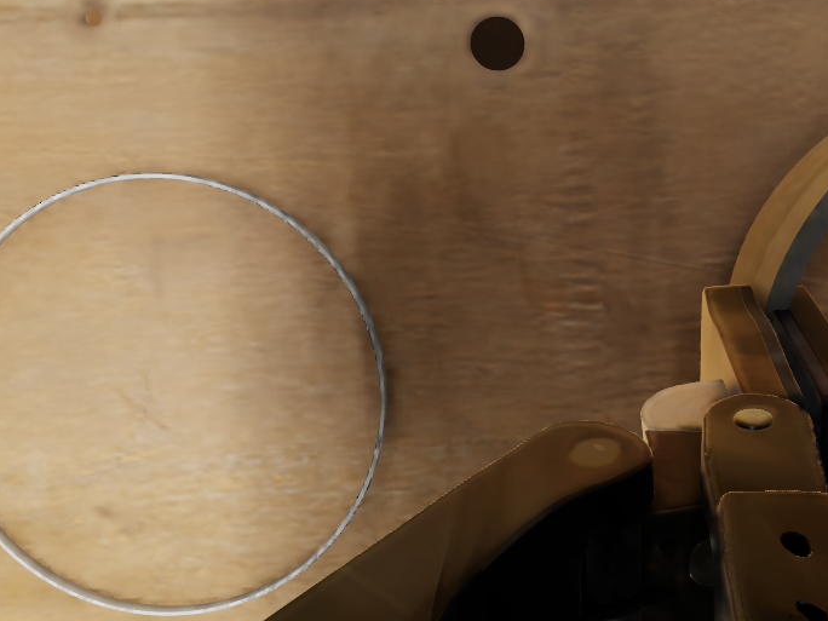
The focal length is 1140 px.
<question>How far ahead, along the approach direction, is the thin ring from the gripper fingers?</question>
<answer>2cm</answer>
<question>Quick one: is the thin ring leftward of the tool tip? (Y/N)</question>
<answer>Y</answer>
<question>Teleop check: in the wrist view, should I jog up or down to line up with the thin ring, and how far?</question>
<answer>down by 4cm</answer>
